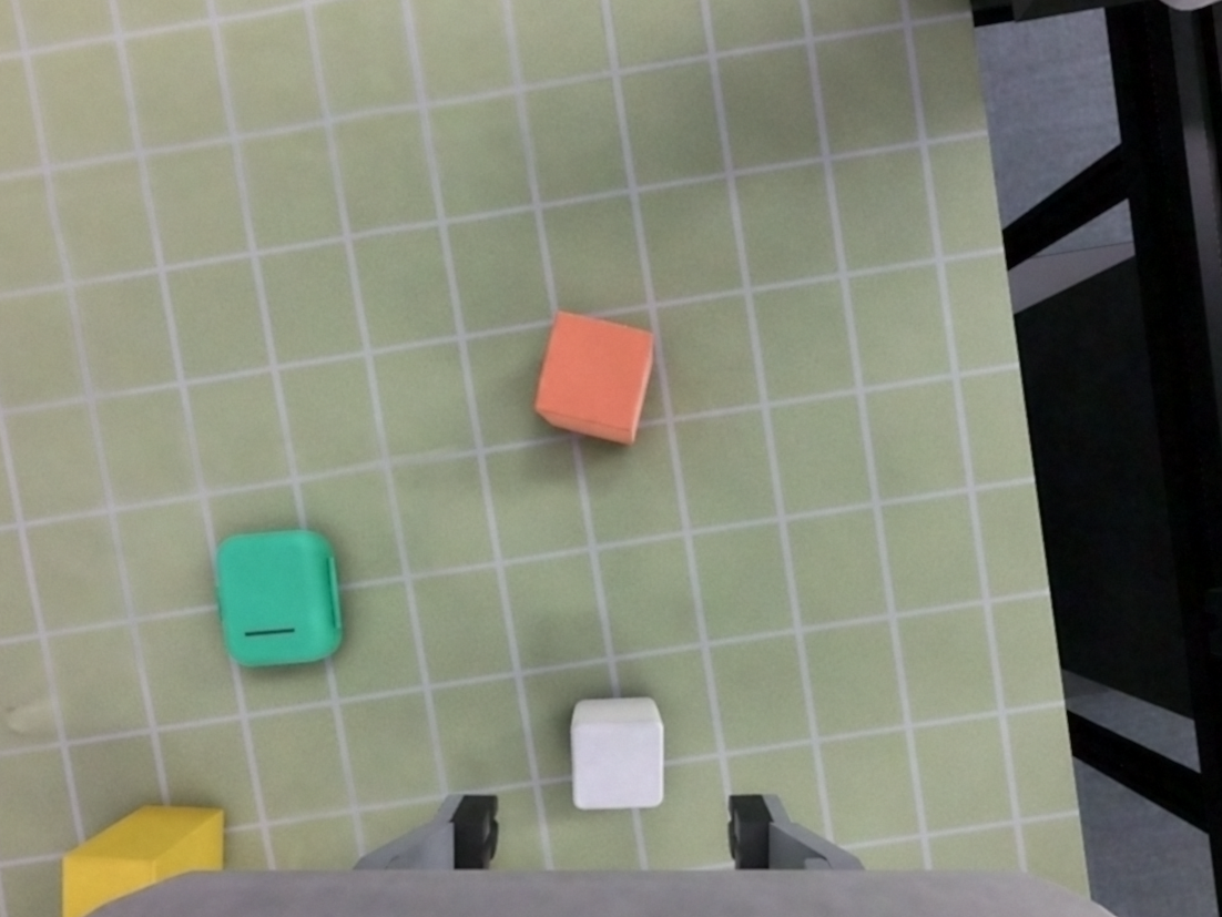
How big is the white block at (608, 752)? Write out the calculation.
Actual span ~ 3.3 cm
Edge pixels: (572, 754), (662, 751)
Span in pixels = sqrt((662 - 572)**2 + (754 - 751)**2) = 90 px
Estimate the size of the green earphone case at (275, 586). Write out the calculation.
Actual span ~ 5.0 cm
Edge pixels: (271, 532), (283, 662)
Span in pixels = sqrt((283 - 271)**2 + (662 - 532)**2) = 131 px
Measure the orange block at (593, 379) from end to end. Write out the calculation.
Actual span ~ 4.2 cm
Edge pixels: (581, 432), (607, 322)
Span in pixels = sqrt((607 - 581)**2 + (432 - 322)**2) = 113 px
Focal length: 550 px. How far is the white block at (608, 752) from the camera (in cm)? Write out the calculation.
Depth = focal length * actual span / span in pixels = 550 * 3.3 / 90 = 20.2 cm
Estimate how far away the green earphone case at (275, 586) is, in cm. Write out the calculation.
Depth = focal length * actual span / span in pixels = 550 * 5.0 / 131 = 21.0 cm
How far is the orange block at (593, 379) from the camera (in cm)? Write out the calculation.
Depth = focal length * actual span / span in pixels = 550 * 4.2 / 113 = 20.4 cm
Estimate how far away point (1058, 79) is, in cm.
94.6
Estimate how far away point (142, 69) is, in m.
0.221
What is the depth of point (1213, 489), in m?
0.259
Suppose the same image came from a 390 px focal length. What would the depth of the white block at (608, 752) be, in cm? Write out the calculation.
Depth = focal length * actual span / span in pixels = 390 * 3.3 / 90 = 14.3 cm
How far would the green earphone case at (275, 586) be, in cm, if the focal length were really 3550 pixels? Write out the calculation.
Depth = focal length * actual span / span in pixels = 3550 * 5.0 / 131 = 135.5 cm
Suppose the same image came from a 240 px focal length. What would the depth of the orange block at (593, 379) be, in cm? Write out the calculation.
Depth = focal length * actual span / span in pixels = 240 * 4.2 / 113 = 8.9 cm
